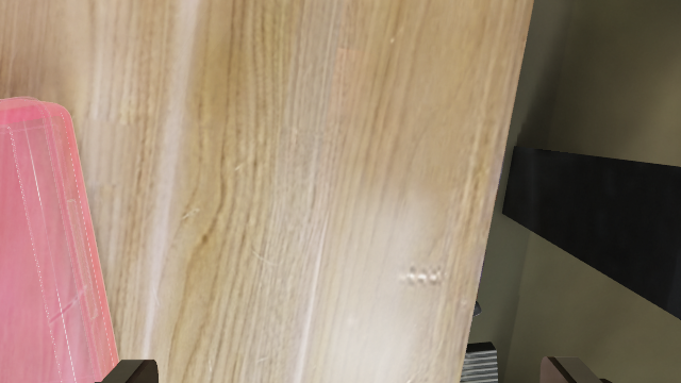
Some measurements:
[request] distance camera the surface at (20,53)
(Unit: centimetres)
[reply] 41.4cm.
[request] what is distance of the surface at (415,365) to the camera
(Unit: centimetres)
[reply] 43.0cm.
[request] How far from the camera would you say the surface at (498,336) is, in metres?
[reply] 1.318m.
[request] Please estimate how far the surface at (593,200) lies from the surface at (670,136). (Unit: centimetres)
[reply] 56.6cm.
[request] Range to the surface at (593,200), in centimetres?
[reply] 82.7cm.
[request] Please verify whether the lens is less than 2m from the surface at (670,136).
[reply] Yes.
